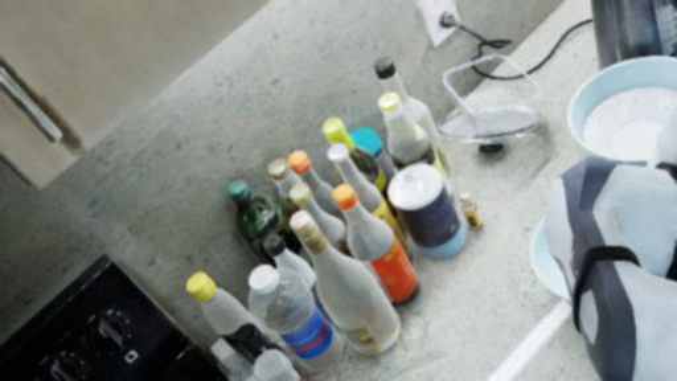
**I need to know if the large light blue bowl at 635,68 is closer than 80in to the camera.
Options: Yes | No**
Yes

**How far away does the clear bottle at 321,343 sit from the point where this was shot?
Options: 85in | 321in | 165in | 43in**
43in

**What depth does the camera see the spot at pixel 25,172 at?
Options: 15in | 26in**
26in

**From the large light blue bowl at 635,68, how far is the spot at pixel 195,200?
Options: 18in | 28in**
28in

